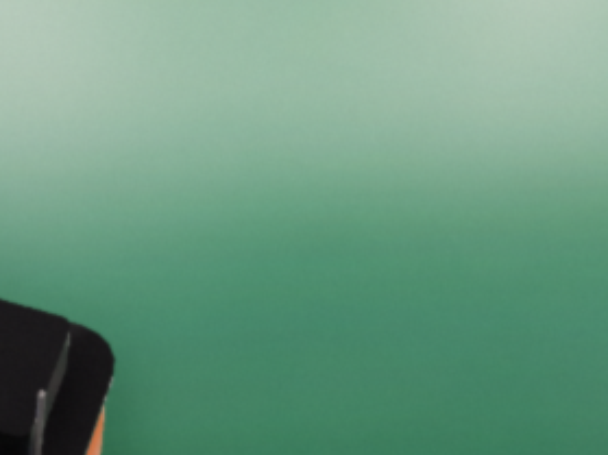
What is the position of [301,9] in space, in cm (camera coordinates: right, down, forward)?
(-0.1, -4.2, 27.8)

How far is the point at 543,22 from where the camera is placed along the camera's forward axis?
0.947 ft

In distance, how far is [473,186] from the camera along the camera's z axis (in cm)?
25.5

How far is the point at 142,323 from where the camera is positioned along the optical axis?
222mm

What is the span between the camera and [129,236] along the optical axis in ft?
0.76

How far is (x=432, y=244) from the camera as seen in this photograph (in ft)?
0.80

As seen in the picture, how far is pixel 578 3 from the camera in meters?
0.29

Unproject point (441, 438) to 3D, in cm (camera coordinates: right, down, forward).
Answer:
(2.1, 3.2, 21.8)

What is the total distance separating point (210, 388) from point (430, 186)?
61 mm

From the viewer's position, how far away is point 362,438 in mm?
216

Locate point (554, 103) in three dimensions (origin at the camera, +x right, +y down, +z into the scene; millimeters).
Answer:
(47, -23, 274)

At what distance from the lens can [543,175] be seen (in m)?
0.26

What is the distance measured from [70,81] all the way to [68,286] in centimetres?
4.6

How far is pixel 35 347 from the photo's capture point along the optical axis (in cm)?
16.8
